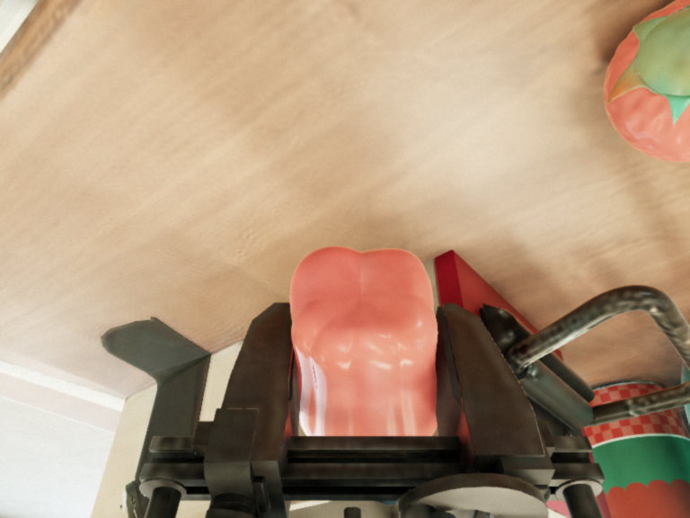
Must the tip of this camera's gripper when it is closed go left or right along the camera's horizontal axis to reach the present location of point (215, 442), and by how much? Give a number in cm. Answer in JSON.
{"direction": "left", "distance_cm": 3.3}

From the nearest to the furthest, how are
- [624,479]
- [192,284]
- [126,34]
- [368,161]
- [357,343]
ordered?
[357,343]
[126,34]
[368,161]
[192,284]
[624,479]

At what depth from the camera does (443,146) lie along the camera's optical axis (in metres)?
0.165

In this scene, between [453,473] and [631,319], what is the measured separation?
0.182m

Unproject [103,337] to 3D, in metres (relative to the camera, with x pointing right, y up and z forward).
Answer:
(-0.127, -0.041, 0.262)

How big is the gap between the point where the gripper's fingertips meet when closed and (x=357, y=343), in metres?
0.037

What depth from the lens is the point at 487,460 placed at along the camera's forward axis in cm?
10.2

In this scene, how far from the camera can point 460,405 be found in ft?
0.366

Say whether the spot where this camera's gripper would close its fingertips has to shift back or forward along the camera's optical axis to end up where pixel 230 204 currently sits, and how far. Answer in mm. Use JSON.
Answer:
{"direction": "forward", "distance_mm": 41}

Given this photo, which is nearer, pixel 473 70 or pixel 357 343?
pixel 357 343

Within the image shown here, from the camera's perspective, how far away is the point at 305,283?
120mm

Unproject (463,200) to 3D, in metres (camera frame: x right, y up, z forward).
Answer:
(0.044, 0.021, 0.184)

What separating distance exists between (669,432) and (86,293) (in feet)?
1.030

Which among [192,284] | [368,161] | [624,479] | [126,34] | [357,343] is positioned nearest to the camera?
[357,343]

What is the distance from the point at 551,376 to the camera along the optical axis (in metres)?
0.193

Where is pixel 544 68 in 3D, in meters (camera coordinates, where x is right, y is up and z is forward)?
(0.057, 0.055, 0.144)

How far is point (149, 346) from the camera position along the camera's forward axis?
0.881 feet

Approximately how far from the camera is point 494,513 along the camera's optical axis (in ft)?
0.319

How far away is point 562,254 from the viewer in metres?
0.207

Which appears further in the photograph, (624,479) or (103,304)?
(624,479)

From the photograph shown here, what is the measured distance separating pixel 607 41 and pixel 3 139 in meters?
0.189

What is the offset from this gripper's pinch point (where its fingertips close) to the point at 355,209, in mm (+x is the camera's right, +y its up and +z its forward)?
(-2, 39, 42)

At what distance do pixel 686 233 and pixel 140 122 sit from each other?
0.678 feet

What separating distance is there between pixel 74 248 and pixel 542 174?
0.186 metres

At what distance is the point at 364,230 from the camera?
19.7 cm

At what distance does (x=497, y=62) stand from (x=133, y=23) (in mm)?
101
